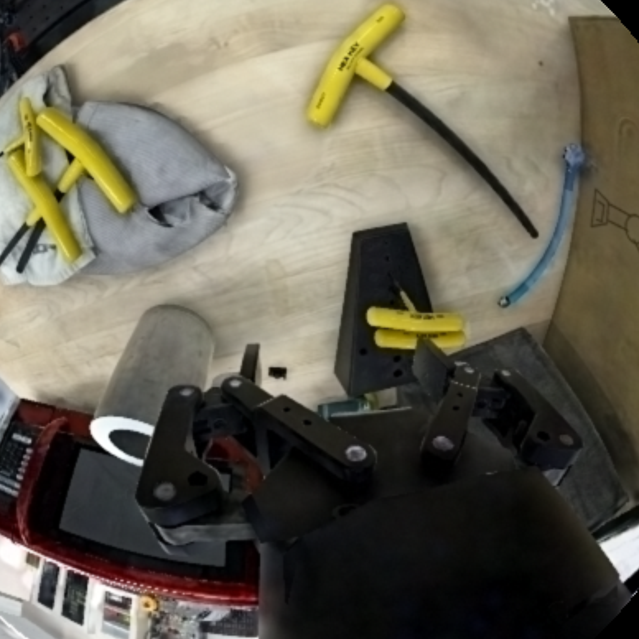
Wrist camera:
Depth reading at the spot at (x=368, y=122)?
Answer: around 22.2 cm
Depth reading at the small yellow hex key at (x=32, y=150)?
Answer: around 14.3 cm
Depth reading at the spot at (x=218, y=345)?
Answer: around 35.8 cm
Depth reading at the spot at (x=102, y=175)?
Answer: around 18.3 cm
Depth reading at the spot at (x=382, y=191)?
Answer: around 26.4 cm
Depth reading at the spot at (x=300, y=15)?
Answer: around 15.6 cm
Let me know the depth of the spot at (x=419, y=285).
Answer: around 30.3 cm
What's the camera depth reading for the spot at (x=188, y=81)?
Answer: around 17.9 cm
